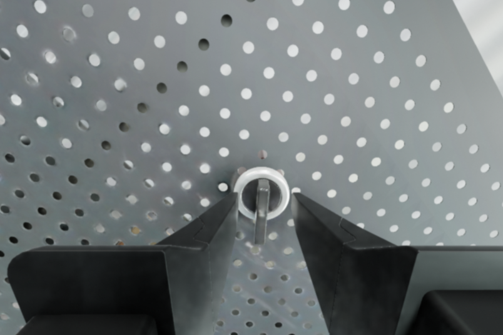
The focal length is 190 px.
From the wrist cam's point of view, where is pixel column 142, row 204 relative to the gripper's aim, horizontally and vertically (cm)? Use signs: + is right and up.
[-7.6, -0.8]
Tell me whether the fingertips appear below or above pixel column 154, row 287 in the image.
above
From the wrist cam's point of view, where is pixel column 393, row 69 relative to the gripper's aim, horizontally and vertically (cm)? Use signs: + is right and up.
[+6.8, +7.2]
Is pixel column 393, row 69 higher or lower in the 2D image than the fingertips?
higher
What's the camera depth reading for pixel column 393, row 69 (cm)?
10.0
